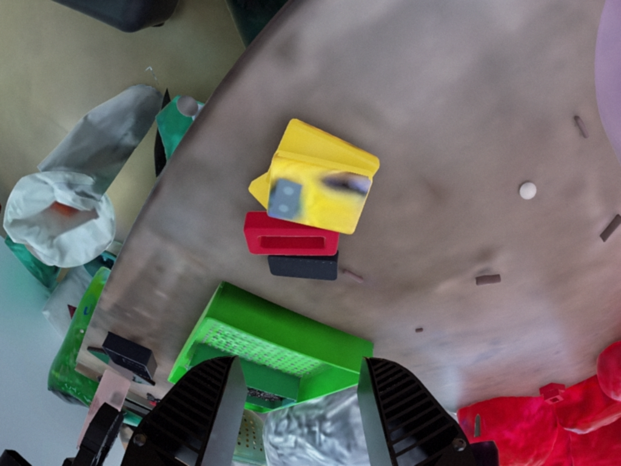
**Question:** How far is the point at (x=191, y=463) from me, looking through this camera?
**Answer:** approx. 7.7 cm

**Question:** I'd like to know which is nearer the camera: the point at (x=490, y=417) or the point at (x=253, y=315).
**Answer:** the point at (x=253, y=315)

**Question:** the depth at the point at (x=520, y=445)?
**Answer:** approx. 29.3 cm

**Question:** camera to the point at (x=13, y=228) distance pls
**Answer:** approx. 53.3 cm

**Question:** At what distance from the camera does the point at (x=476, y=414) appear?
**Answer:** approx. 34.5 cm

**Question:** Tell me the distance from the viewpoint to the point at (x=216, y=409).
**Answer:** approx. 8.0 cm

